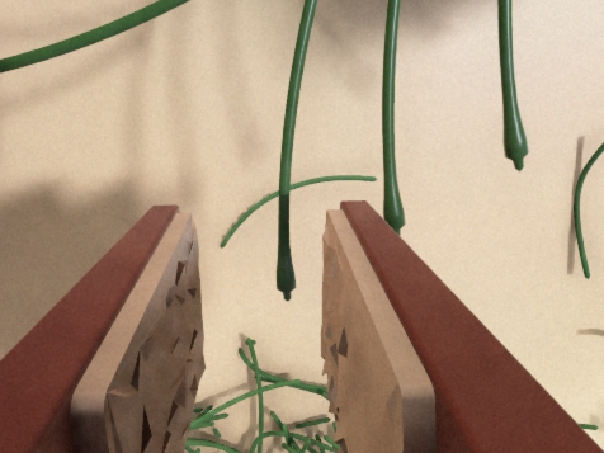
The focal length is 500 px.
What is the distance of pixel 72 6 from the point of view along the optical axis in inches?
5.78

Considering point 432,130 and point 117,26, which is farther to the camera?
point 432,130

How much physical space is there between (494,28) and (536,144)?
40 millimetres

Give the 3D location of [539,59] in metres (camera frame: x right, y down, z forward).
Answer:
(0.073, -0.052, 0.162)

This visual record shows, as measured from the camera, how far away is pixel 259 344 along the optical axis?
0.187m

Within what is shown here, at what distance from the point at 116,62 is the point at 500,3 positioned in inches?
4.63

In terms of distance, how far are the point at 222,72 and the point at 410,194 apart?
0.241 ft

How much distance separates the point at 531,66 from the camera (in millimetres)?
163

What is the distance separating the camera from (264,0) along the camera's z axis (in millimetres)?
151

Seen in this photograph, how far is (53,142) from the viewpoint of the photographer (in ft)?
0.520

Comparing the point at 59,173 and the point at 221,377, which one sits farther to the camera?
the point at 221,377

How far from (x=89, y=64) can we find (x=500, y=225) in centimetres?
14.5

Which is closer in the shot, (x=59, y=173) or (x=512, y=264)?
(x=59, y=173)

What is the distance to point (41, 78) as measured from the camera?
152 millimetres

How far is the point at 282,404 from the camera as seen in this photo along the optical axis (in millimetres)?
196

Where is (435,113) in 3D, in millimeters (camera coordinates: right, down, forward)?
(42, -36, 165)

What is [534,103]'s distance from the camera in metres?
0.167
